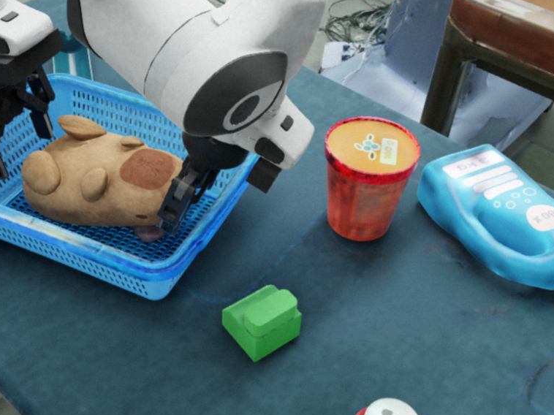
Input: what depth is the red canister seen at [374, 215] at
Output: 800 millimeters
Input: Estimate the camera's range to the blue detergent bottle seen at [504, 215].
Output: 800 millimeters
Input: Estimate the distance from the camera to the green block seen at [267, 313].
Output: 676 millimeters
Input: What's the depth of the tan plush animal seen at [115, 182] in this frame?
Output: 751 millimeters
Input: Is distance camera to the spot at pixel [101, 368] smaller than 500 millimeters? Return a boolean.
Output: false
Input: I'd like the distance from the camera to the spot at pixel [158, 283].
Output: 700 millimeters
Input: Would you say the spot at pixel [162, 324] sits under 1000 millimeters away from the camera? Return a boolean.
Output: true
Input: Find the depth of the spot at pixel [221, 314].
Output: 743 millimeters
